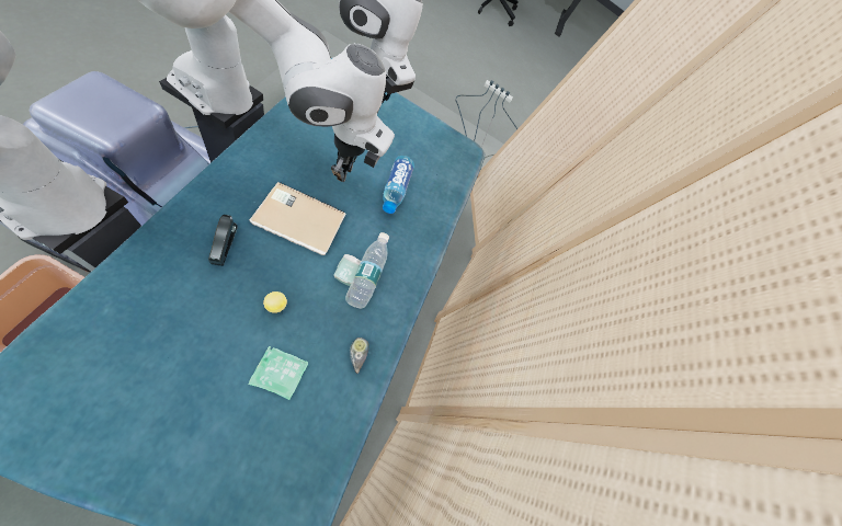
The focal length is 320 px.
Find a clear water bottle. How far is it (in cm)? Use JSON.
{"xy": [362, 282], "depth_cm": 83.2}
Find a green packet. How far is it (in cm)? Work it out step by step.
Pixel: (288, 374)
Edges: (259, 363), (298, 383)
Size in the image = sqrt((298 - 259)**2 + (383 - 363)**2) = 44 px
Actual size ~ 9.9 cm
Distance = focal length * actual size / size in the image = 320 * 9.9 / 44 = 72.0 cm
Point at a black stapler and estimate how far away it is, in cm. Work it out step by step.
Pixel: (217, 254)
Edges: (214, 264), (231, 216)
Size in the image = sqrt((231 - 214)**2 + (264 - 216)**2) = 51 px
Actual size ~ 12.6 cm
Distance = focal length * actual size / size in the image = 320 * 12.6 / 51 = 79.1 cm
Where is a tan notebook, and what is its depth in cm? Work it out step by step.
Pixel: (311, 229)
Edges: (263, 201), (335, 234)
Size in the image = sqrt((335 - 263)**2 + (234 - 201)**2) = 79 px
Actual size ~ 21.4 cm
Distance = focal length * actual size / size in the image = 320 * 21.4 / 79 = 86.7 cm
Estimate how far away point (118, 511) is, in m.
0.570
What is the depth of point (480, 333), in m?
1.102
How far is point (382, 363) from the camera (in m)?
0.832
